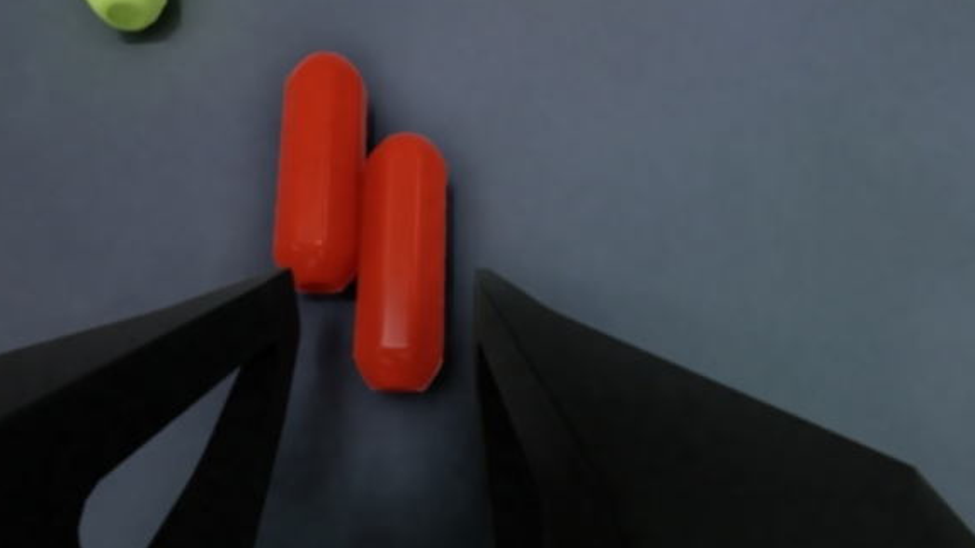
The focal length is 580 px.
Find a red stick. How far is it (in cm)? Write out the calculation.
Pixel: (412, 188)
Endpoints: (398, 391), (402, 133)
Size in the image = sqrt((402 - 398)^2 + (391 - 133)^2) = 258 px
Physical size ≈ 5.4 cm
Distance = focal length * physical size / size in the image = 580 * 5.4 / 258 = 12.1 cm
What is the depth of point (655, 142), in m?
0.14
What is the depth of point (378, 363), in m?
0.11
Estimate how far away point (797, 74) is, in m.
0.15
